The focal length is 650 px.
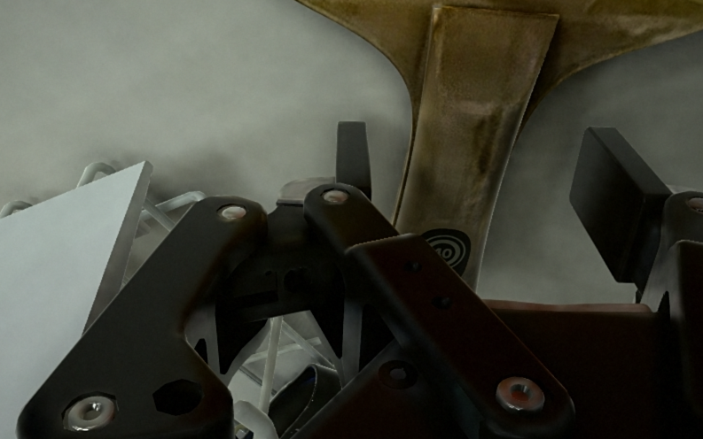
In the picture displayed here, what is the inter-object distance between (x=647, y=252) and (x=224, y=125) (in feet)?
0.372

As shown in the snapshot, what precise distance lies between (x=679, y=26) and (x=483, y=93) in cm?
4.4

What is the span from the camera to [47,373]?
0.384 feet

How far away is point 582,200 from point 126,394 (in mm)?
121

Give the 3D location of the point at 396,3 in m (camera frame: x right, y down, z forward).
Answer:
(0.010, -0.047, 0.141)

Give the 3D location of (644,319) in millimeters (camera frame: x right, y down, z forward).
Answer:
(43, 15, 97)

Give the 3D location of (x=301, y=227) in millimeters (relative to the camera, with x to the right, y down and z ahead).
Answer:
(-9, 2, 121)

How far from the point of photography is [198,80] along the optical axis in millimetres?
173

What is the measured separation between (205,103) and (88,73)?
0.031m

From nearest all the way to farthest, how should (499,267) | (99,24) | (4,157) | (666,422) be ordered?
(666,422) → (99,24) → (4,157) → (499,267)

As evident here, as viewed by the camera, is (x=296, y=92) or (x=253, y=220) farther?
(x=296, y=92)

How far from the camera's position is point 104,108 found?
181 mm

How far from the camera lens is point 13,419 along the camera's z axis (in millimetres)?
113

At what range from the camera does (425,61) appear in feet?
0.498

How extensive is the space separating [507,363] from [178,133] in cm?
13.5

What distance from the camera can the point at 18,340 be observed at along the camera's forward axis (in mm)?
128

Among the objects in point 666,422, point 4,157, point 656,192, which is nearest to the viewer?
point 666,422

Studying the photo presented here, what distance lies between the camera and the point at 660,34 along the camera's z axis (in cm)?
14.5

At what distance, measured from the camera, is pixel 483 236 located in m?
0.184

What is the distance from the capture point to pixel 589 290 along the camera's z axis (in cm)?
23.6

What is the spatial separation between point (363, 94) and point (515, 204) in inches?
2.49

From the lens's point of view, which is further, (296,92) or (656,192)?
(296,92)

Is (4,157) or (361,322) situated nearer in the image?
(361,322)
